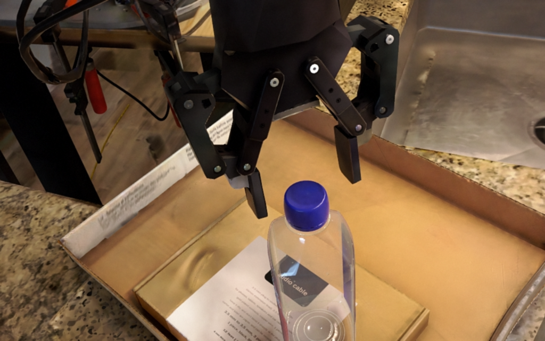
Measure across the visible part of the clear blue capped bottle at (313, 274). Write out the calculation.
True span ≈ 5.9 cm
Edges: (272, 276), (354, 274)
Apparent span = √((354 - 272)² + (276 - 274)²) = 82 px
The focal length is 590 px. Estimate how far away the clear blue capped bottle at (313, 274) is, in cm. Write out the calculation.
Distance = focal length × true span / apparent span = 590 × 5.9 / 82 = 42.5 cm
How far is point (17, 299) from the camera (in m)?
0.615
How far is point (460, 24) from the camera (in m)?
1.139
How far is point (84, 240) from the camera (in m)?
0.633
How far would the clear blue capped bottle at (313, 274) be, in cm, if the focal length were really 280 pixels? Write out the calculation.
Distance = focal length × true span / apparent span = 280 × 5.9 / 82 = 20.1 cm
